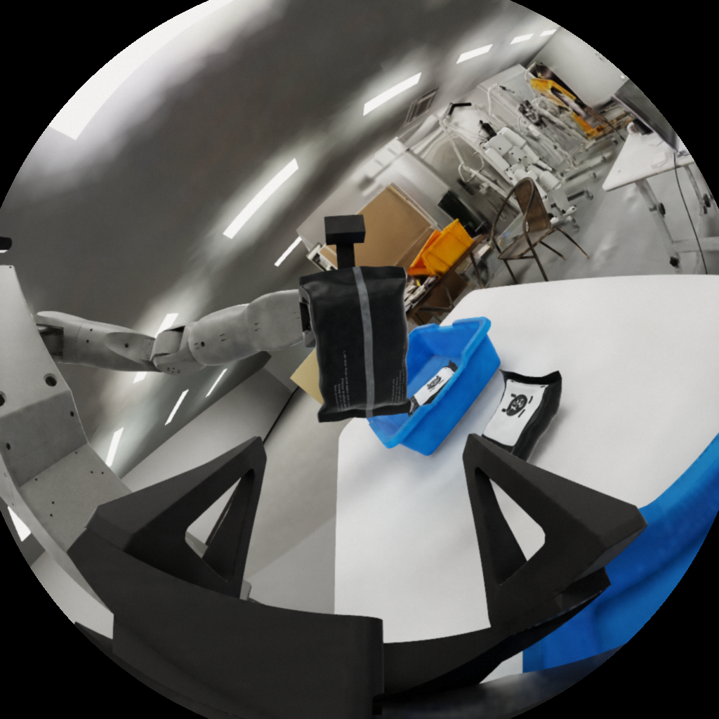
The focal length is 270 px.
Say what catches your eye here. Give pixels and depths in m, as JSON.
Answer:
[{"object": "chair", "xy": [533, 196], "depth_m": 1.209}, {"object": "packet", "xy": [344, 317], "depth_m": 0.188}, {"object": "orange bin", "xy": [451, 245], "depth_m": 1.281}]

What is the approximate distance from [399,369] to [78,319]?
77.1 centimetres

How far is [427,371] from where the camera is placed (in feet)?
1.986

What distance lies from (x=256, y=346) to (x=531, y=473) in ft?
1.404

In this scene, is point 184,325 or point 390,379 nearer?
point 390,379

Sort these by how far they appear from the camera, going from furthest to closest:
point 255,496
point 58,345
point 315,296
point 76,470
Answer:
point 58,345, point 76,470, point 315,296, point 255,496

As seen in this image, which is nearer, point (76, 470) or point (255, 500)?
point (255, 500)

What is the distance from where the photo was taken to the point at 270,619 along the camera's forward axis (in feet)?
0.086

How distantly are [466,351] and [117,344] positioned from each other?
0.726 m

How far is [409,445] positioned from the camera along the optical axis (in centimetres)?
35.6

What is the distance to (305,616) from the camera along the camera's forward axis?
0.089 feet

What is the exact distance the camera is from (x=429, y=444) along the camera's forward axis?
0.363 m

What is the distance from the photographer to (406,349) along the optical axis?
0.207 metres

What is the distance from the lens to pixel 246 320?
412mm

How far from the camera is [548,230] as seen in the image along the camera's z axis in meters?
1.317

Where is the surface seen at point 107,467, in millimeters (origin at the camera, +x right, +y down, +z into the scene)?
(-434, 186, 288)

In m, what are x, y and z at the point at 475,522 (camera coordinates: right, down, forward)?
(0.046, 0.064, 0.086)

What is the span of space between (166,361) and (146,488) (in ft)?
1.811
